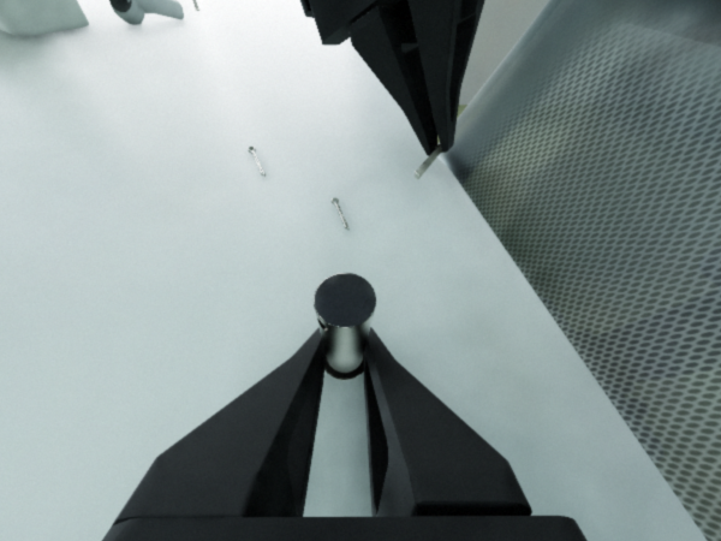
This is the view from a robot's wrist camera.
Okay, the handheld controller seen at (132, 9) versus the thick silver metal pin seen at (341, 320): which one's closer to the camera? the thick silver metal pin
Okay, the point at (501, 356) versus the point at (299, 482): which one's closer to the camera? the point at (299, 482)
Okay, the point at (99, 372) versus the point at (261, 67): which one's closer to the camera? the point at (99, 372)
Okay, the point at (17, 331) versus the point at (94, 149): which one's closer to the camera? the point at (17, 331)
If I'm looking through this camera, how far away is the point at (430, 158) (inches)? 5.7 inches
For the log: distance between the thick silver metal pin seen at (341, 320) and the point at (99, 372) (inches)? 6.1 inches
